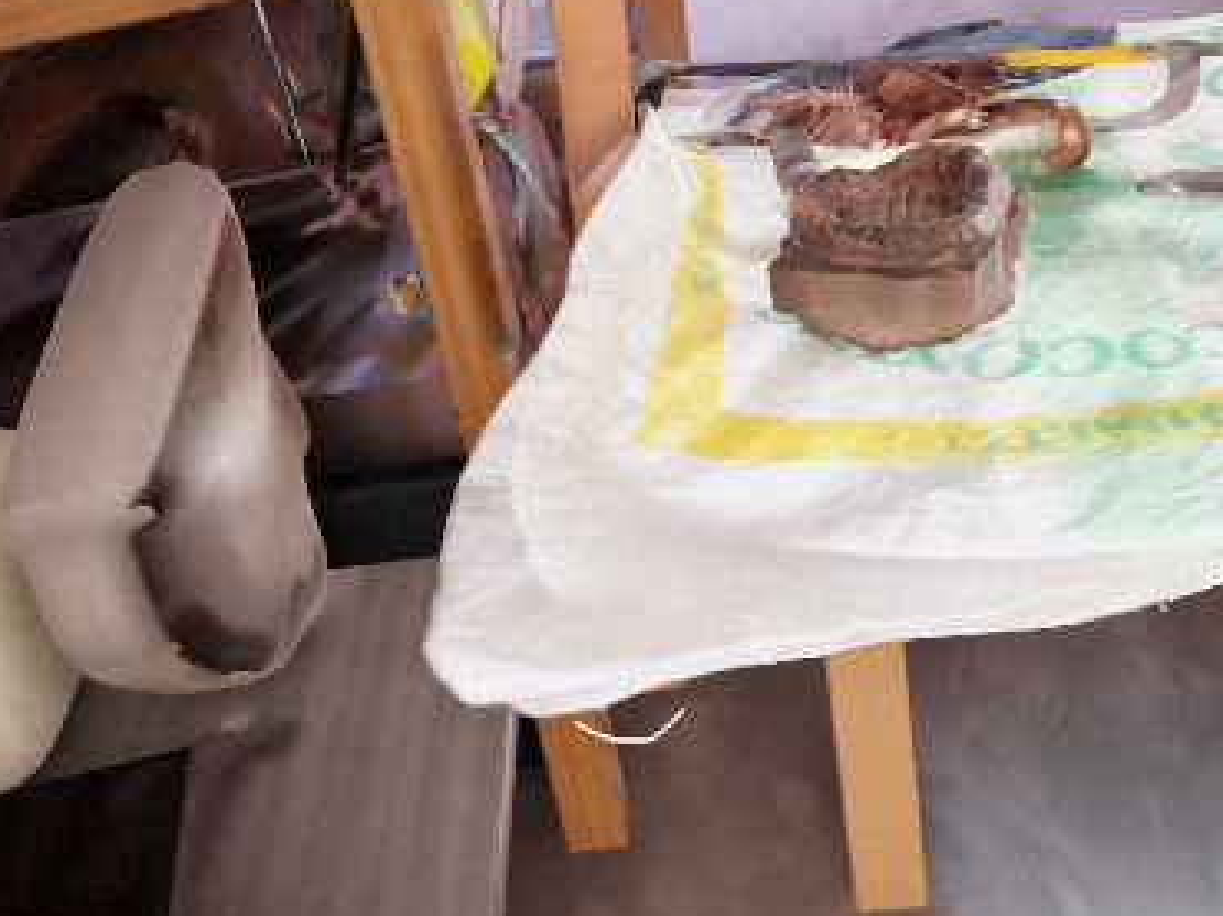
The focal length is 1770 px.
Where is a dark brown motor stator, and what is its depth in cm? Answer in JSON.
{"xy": [887, 286], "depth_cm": 90.0}
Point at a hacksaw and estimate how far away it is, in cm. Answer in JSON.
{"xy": [1188, 54], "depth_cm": 113.1}
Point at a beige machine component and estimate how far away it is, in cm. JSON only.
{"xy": [196, 580], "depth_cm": 78.7}
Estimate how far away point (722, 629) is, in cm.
66.7
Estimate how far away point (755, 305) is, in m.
0.996
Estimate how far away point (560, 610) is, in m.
0.687
